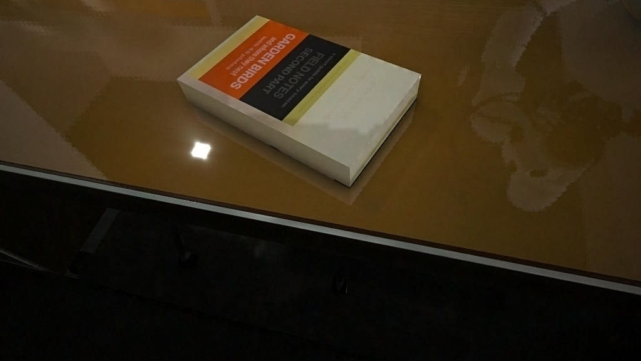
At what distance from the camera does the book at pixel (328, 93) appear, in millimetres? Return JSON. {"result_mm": 336}
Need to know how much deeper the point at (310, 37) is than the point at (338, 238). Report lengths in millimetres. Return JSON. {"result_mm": 65}
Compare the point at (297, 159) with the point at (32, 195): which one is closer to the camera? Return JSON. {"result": "point at (297, 159)"}
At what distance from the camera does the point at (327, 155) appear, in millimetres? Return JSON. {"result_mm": 295}
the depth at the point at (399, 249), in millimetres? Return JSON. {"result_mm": 309}
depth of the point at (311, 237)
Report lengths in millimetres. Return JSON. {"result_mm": 335}
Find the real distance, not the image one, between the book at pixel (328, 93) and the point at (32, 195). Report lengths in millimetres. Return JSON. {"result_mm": 967}
